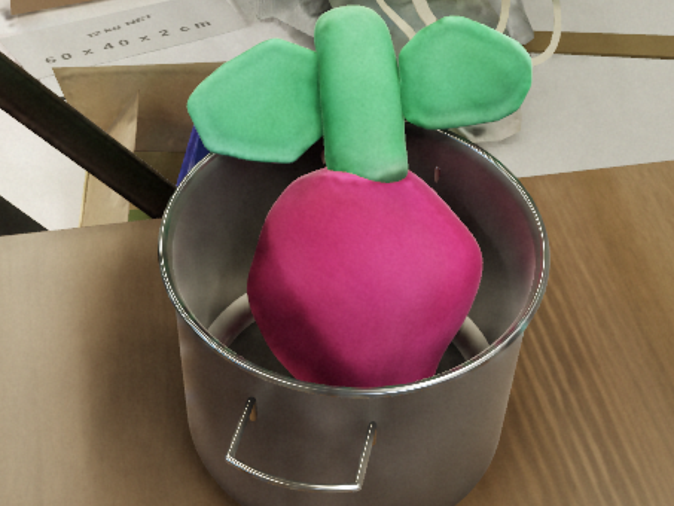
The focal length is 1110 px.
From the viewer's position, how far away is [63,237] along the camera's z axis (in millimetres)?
360

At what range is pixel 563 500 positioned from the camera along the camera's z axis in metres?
0.297

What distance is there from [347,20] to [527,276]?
79 mm

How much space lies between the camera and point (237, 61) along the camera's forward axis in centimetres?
28.5

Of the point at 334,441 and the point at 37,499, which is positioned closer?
the point at 334,441

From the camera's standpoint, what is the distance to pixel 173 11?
1.669 meters

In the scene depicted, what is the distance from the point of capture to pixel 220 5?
5.519 feet

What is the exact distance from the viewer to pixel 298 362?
28.9 cm

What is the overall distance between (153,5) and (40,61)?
0.207m

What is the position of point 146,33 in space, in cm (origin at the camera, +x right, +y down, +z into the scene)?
(-28.1, -32.4, 162.7)

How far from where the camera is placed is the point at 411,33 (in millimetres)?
1378

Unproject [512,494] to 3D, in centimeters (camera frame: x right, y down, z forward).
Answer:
(4.6, 6.4, 29.8)

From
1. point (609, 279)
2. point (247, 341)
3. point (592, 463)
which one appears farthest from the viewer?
point (609, 279)

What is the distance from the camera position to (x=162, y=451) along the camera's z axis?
0.304 m

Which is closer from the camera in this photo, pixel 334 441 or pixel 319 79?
pixel 334 441

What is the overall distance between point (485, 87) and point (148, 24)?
1427 mm

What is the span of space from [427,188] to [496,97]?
29mm
